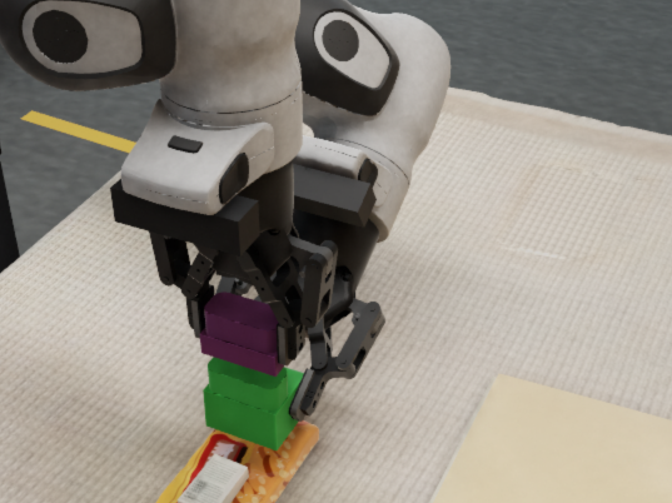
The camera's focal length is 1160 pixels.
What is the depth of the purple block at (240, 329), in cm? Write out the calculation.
Physical size ≈ 5.6 cm
Endpoints: (205, 319), (276, 341)
Size in pixels = √((276 − 205)² + (341 − 319)²) = 74 px
Distance = focal length × physical size / size in pixels = 1160 × 5.6 / 74 = 87.8 cm
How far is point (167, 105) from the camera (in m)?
0.71
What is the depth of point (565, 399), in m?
0.97
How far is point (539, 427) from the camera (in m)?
0.94
